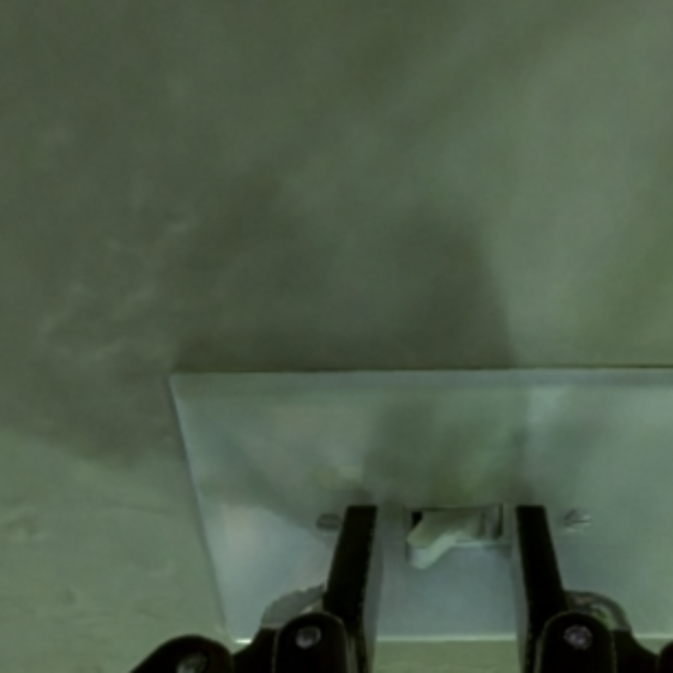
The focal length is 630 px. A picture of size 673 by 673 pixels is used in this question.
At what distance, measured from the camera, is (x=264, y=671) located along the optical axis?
0.10m

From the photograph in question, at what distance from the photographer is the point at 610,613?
0.10 m

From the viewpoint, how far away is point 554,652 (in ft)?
0.30

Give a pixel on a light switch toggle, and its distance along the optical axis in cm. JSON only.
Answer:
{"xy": [443, 532], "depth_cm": 13.9}

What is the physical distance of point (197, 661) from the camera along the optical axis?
0.10m

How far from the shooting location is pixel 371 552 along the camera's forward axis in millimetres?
127

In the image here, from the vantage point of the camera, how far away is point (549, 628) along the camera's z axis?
97 millimetres

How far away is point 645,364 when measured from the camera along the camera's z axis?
5.09 inches

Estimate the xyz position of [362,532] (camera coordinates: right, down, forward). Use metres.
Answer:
(0.006, 0.045, 0.133)

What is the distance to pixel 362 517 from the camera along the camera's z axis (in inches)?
5.46
